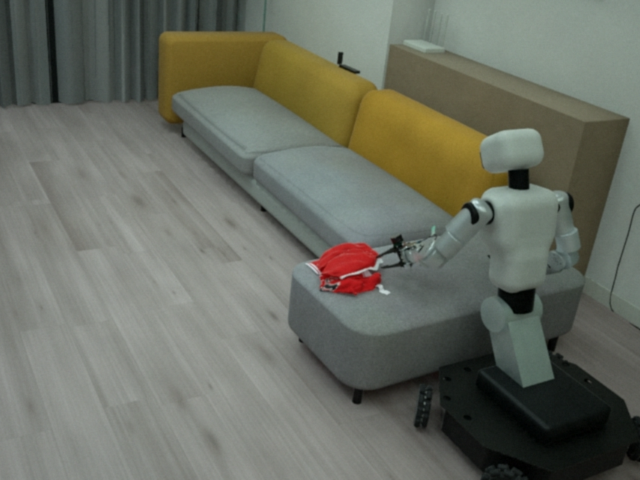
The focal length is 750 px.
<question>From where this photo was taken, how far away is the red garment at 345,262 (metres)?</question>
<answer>2.77 meters.</answer>
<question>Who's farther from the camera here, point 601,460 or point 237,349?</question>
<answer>Point 237,349.</answer>
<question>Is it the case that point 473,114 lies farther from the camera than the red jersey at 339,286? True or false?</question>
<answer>True.</answer>
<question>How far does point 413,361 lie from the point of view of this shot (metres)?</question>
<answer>2.68 meters.</answer>
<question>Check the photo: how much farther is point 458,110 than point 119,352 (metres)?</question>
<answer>1.07 meters.</answer>
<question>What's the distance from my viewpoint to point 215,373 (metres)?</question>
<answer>2.79 meters.</answer>
